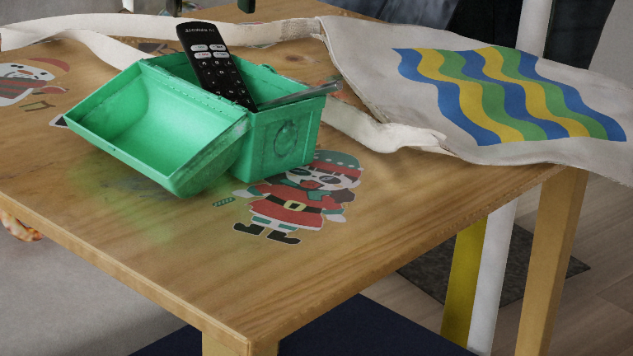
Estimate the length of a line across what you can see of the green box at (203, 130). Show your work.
Physical size ≈ 18.1 cm
Edge pixels: (88, 96), (309, 163)
Apparent size = √((309 - 88)² + (163 - 96)²) = 231 px
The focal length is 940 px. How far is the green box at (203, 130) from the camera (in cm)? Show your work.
Distance from the camera = focal length · physical size / apparent size = 940 · 18.1 / 231 = 73.7 cm
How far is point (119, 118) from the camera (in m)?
0.752
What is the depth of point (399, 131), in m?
0.761
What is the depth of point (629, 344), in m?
2.244
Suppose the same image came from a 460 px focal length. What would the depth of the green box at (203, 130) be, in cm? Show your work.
Distance from the camera = focal length · physical size / apparent size = 460 · 18.1 / 231 = 36.0 cm
